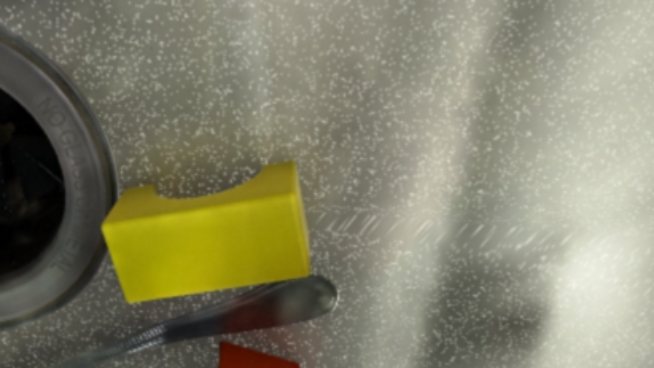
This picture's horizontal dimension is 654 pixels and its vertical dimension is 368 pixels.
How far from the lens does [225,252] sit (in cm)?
17.7

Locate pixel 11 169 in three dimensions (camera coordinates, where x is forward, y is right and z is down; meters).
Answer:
(0.244, -0.139, -0.006)

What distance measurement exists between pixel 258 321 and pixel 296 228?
0.060m

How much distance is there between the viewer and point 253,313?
218 millimetres

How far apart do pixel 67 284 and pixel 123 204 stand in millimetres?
51

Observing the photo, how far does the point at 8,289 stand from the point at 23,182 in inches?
2.27

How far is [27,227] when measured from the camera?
0.239 meters

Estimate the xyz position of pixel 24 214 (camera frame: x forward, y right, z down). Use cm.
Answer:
(24.3, -13.2, 1.4)

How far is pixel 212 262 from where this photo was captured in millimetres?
178

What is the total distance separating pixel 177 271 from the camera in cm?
17.9

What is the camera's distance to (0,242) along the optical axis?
0.235 metres

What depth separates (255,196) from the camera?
0.173 metres

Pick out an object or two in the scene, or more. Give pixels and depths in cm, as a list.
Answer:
- yellow block (247, 239): 17.6 cm

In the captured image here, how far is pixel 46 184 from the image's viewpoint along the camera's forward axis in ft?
0.809
